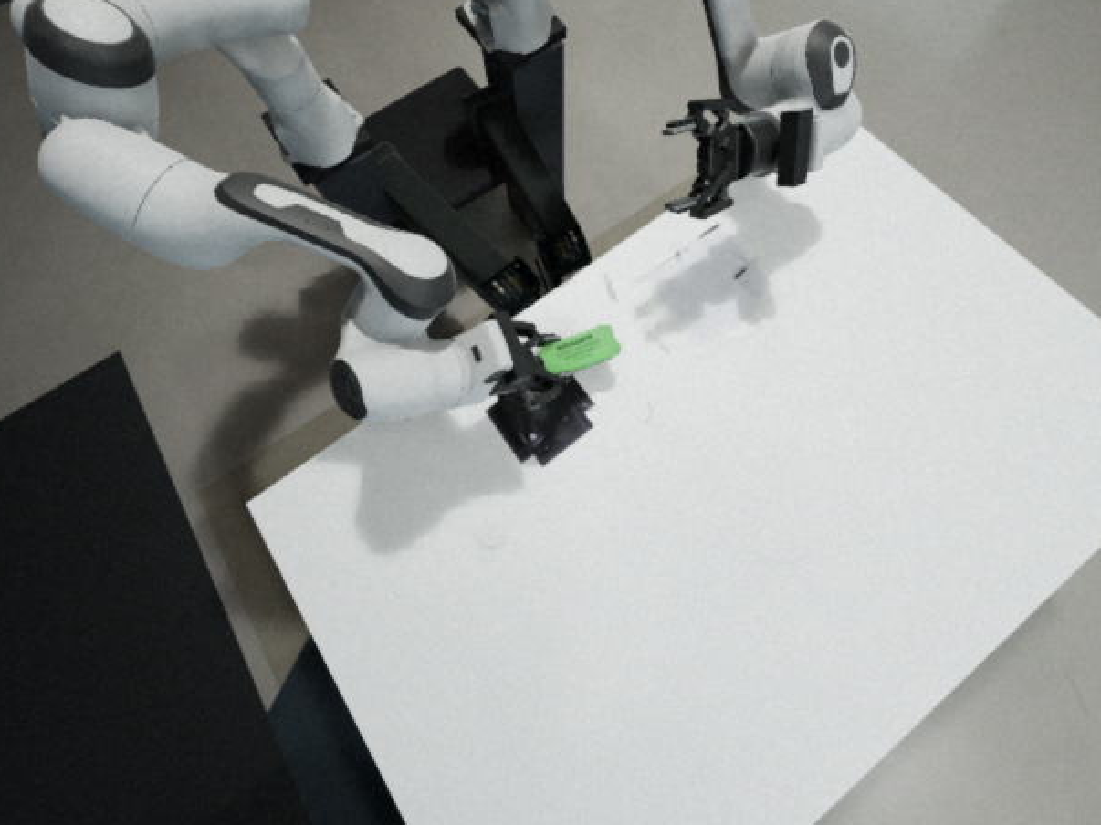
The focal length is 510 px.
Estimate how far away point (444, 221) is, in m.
1.166
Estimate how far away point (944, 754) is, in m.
1.245
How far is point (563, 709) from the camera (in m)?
0.697
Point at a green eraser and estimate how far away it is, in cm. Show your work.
Location: (587, 342)
Edges: (544, 365), (615, 338)
Size in pixels = √((615 − 544)² + (365 − 338)²) = 76 px
Actual size ≈ 11.7 cm
Depth = focal length × actual size / size in pixels = 510 × 11.7 / 76 = 78.5 cm
